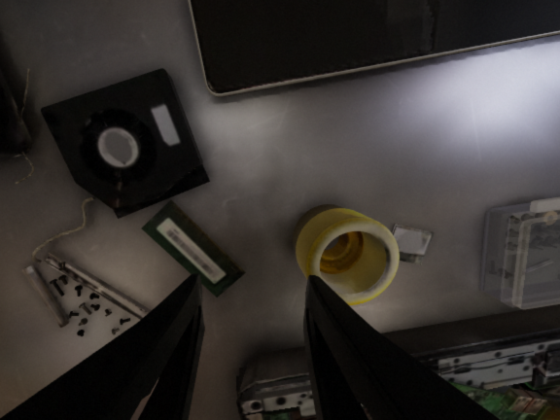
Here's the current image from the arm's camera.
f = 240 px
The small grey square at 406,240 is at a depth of 176 mm.
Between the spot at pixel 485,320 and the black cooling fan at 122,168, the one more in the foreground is the black cooling fan at 122,168.
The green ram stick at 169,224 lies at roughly 142 mm from the camera.
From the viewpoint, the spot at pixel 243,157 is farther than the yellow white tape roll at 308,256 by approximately 22 mm.
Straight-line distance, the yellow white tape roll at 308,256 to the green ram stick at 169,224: 87 mm.
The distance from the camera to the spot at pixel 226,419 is 186 mm.
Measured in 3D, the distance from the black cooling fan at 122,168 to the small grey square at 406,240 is 184 mm.
